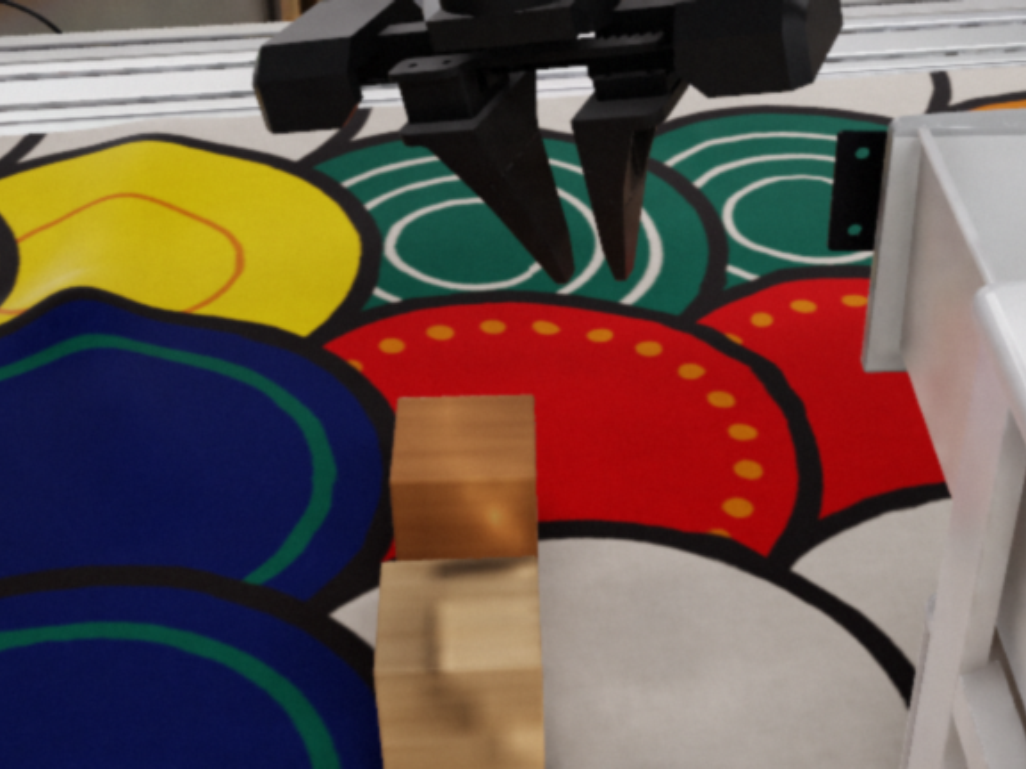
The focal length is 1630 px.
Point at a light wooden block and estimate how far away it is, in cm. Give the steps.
Pixel: (431, 696)
Edges: (374, 666), (541, 662)
Apparent size = √((541 - 374)² + (666 - 662)²) = 167 px
Actual size ≈ 4.9 cm
Distance from the camera = focal length · actual size / apparent size = 1630 · 4.9 / 167 = 47.8 cm
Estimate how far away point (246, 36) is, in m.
0.99
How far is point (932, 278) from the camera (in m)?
0.47
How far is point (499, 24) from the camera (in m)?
0.50
